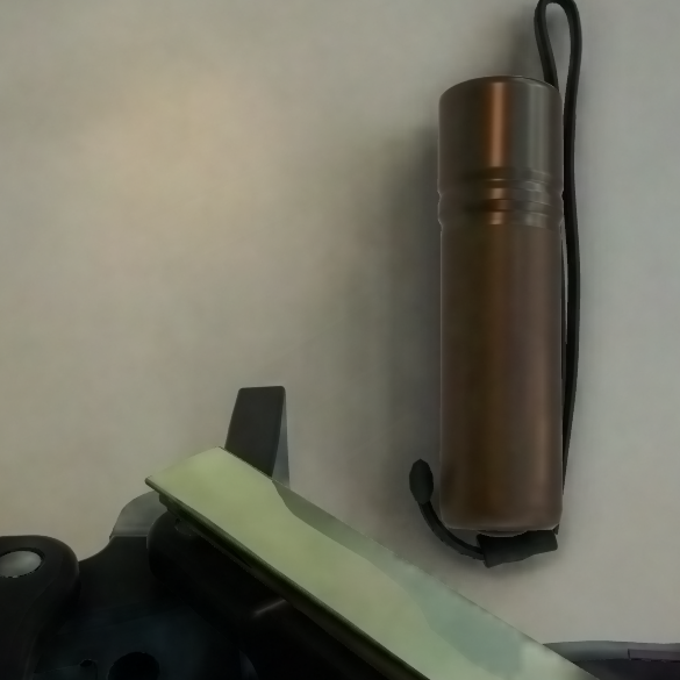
farthest of the flashlight at (527, 384) and the spot at (643, 38): the spot at (643, 38)
estimated depth of the spot at (222, 162): 230 mm
real distance the spot at (656, 637) to the flashlight at (527, 384): 65 mm
depth of the spot at (329, 131): 230 mm
